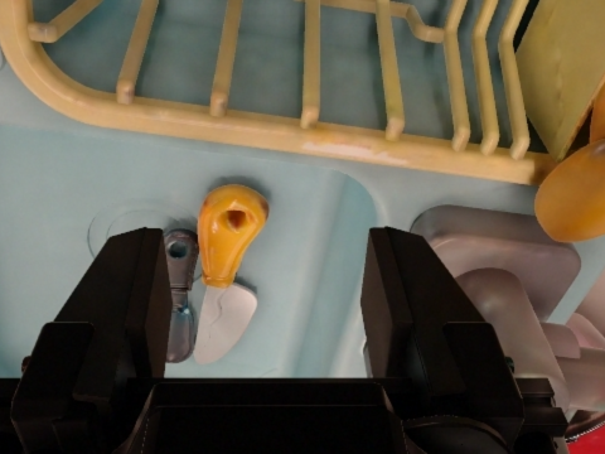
Along the camera's viewing axis, the spot at (248,281) is 30.0 cm out.
Of the beige drying rack seen at (562,78) and the yellow handled white utensil seen at (223,308), the more remote from the camera is the yellow handled white utensil.
The segment joining the beige drying rack seen at (562,78) and the yellow handled white utensil seen at (223,308) has a length of 19.0 cm.
The distance between the camera and the spot at (235,396) comes out to 6.9 cm.
